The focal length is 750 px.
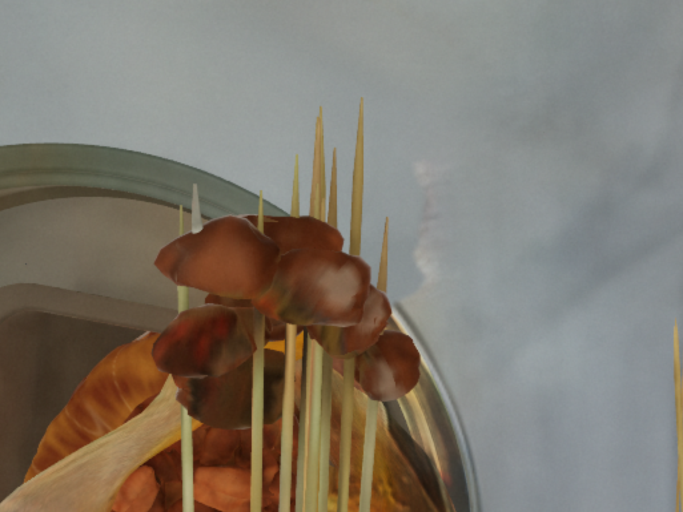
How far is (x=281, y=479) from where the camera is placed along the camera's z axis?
0.196m

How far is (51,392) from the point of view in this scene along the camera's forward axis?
0.419m

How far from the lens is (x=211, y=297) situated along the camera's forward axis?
195 mm

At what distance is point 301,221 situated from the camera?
0.180 m

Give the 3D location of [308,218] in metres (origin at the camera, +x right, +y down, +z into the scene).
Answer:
(-0.008, -0.009, 0.182)

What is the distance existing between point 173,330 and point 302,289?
0.034m

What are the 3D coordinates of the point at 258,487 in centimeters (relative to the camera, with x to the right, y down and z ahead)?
(-2.1, 5.7, 18.9)

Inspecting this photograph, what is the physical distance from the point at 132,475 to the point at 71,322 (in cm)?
9.6

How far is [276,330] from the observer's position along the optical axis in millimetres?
197

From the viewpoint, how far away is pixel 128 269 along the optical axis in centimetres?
41.5

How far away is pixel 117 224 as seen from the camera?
410 millimetres

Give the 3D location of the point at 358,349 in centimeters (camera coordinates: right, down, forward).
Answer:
(0.4, 2.3, 18.9)

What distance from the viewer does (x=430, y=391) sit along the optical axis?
1.181 ft

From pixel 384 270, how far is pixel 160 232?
0.790 ft

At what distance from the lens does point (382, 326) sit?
0.190 meters
